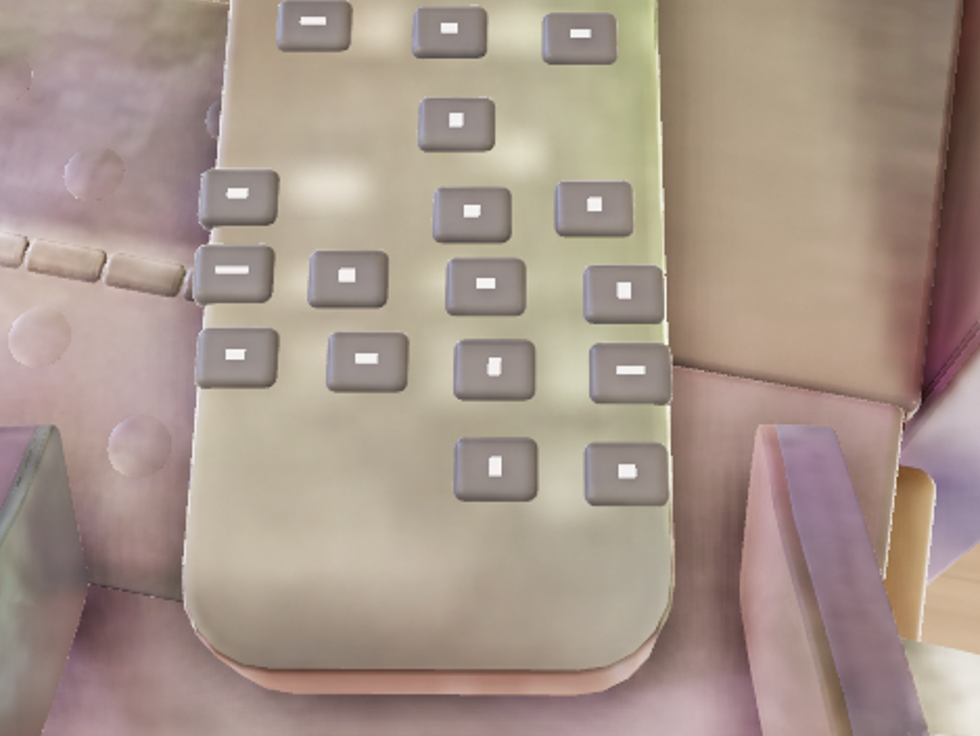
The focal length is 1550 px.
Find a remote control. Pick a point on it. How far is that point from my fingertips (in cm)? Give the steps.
Where the fingertips would meet: at (412, 467), depth: about 14.7 cm
Remote control: at (391, 408), depth: about 13.3 cm
Forward = object depth - fingertip depth = 13.3 - 14.7 = -1.4 cm
Right of the fingertips: about -0.1 cm
Down from the fingertips: about -0.7 cm
Straight-line distance = sqrt(forward^2 + right^2 + down^2) = sqrt((-1.4)^2 + (-0.1)^2 + (-0.7)^2) = 1.6 cm
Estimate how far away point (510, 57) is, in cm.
14.5
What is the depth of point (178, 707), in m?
0.145
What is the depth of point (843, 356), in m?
0.154
